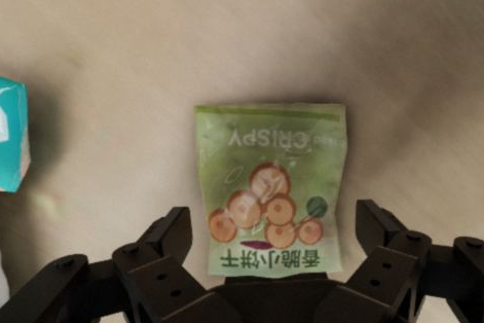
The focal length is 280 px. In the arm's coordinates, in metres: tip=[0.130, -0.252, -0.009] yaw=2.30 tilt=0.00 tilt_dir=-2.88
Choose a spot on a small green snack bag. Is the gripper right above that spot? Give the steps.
Small green snack bag: at (281, 173)
Going straight down, the gripper lands at: (273, 207)
Gap right in the image ≈ 0.005 m
Gap up in the image ≈ 0.019 m
Image right, in the arm's axes = (cos(yaw), sin(yaw)) = (cos(2.30), sin(2.30)) = (-0.666, 0.746)
Image up, in the arm's axes = (-sin(yaw), cos(yaw)) = (-0.746, -0.666)
Move = gap right × image right + gap up × image up = 0.005 × (-0.666, 0.746) + 0.019 × (-0.746, -0.666) = (-0.018, -0.009) m
Target = tip + move = (0.130, -0.252) + (-0.018, -0.009) = (0.112, -0.261) m
Distance to move = √((-0.018)² + (-0.009)²) = 0.02012 m
Lined up (within 0.02 m)? 0.02012 ≥ 0.02, so no
